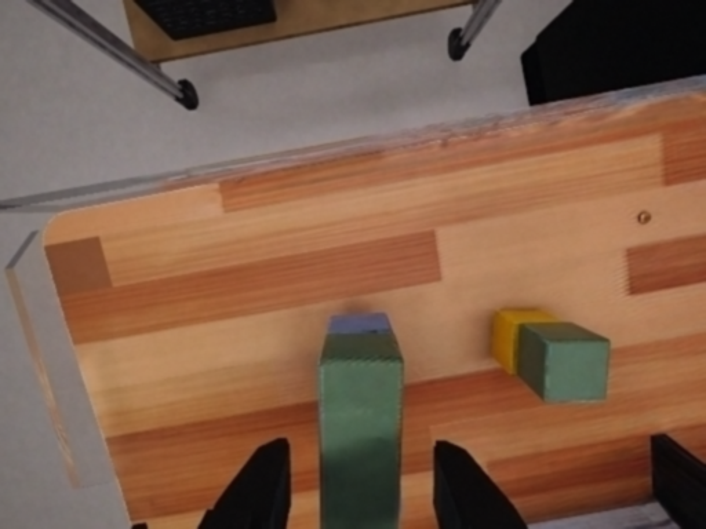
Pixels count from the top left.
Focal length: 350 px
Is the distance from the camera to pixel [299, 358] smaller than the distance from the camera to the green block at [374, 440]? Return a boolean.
false

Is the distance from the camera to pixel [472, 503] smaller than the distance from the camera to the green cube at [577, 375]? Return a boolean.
true

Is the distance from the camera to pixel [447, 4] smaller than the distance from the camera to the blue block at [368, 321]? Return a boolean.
false

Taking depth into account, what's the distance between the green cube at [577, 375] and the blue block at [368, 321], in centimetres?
9.6 cm

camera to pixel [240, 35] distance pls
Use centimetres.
53.0 cm

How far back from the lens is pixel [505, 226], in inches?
8.1 in

